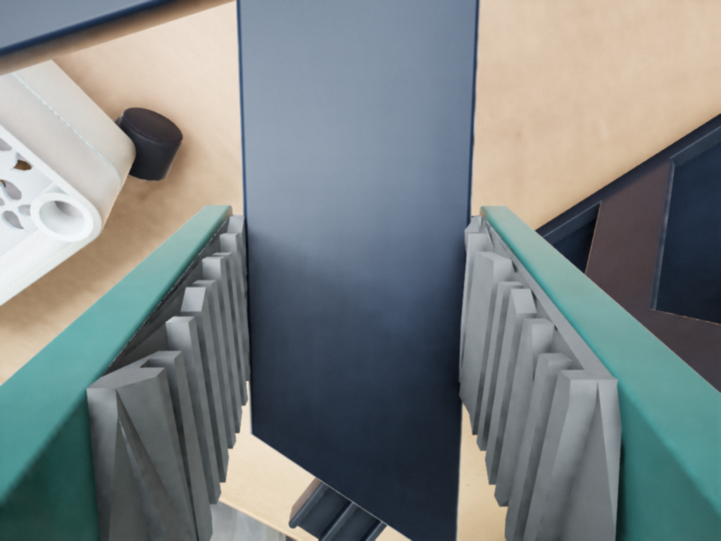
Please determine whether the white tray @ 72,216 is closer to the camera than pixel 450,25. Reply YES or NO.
NO
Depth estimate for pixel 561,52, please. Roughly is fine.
23 cm
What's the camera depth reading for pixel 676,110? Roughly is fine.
25 cm
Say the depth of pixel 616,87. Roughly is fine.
24 cm
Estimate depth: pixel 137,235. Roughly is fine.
26 cm
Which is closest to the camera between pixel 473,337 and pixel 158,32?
Pixel 473,337
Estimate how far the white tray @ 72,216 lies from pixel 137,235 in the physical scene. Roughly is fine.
9 cm
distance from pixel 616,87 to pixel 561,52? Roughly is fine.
4 cm
